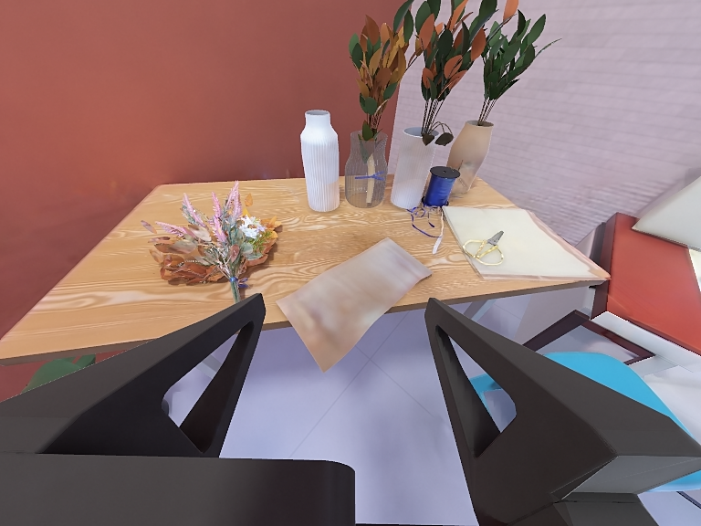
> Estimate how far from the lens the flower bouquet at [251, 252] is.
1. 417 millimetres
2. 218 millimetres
1. 417 millimetres
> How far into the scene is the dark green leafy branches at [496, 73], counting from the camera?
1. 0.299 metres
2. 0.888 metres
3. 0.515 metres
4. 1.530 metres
3. 0.515 metres
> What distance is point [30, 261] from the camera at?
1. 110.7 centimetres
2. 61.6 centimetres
2. 61.6 centimetres
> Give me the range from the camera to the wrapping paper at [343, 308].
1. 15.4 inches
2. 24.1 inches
1. 15.4 inches
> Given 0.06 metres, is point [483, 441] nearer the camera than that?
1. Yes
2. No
2. No
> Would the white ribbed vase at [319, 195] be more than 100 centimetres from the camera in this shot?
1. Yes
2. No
2. No
